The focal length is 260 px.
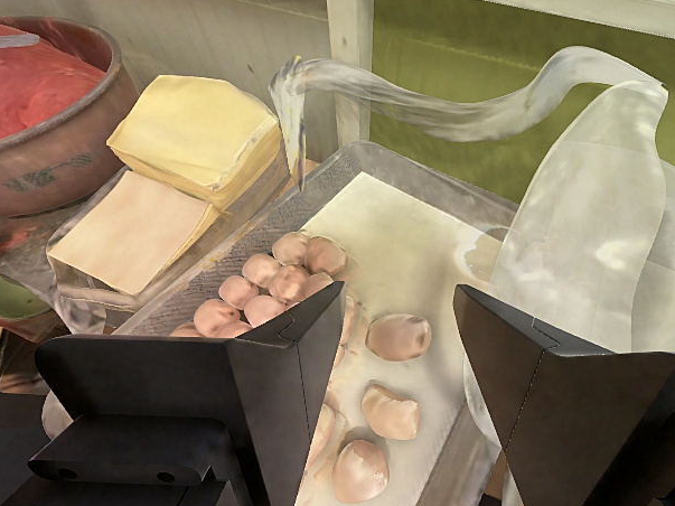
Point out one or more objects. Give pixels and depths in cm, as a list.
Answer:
- clear bag [292,80]: 24.8 cm
- wrapper [137,228]: 24.9 cm
- wonton [376,401]: 17.2 cm

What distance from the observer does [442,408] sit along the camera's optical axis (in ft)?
0.575

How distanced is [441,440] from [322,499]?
3.40 inches

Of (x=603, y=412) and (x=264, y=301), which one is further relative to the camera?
(x=264, y=301)

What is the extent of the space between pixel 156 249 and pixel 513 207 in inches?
12.13

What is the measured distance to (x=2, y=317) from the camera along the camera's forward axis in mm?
641

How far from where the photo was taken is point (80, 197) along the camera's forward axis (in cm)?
31.7

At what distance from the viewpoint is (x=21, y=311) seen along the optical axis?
67.2cm

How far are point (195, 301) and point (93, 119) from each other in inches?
7.70

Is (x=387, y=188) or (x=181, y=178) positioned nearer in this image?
(x=181, y=178)

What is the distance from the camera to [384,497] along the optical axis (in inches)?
6.00

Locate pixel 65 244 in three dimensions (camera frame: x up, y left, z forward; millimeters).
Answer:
(3, 214, 248)

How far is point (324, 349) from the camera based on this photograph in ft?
0.258

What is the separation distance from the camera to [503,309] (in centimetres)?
7.2

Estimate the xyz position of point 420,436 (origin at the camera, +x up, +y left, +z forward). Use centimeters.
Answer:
(-13.0, -6.0, 16.8)

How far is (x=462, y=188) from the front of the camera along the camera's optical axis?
0.247 m

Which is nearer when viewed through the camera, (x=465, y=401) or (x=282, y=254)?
(x=465, y=401)

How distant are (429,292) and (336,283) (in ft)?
0.508
